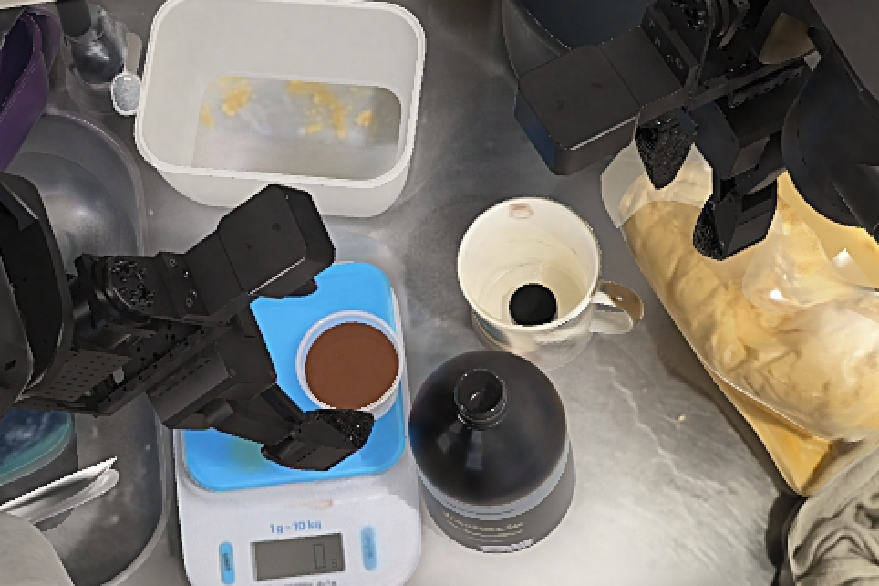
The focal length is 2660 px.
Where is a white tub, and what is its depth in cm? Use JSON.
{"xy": [234, 81], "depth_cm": 176.6}
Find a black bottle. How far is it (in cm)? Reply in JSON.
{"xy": [473, 462], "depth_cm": 149.7}
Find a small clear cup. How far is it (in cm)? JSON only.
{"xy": [336, 347], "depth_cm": 161.4}
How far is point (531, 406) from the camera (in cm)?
150.3
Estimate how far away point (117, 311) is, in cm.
135.0
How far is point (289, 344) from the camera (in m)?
1.66
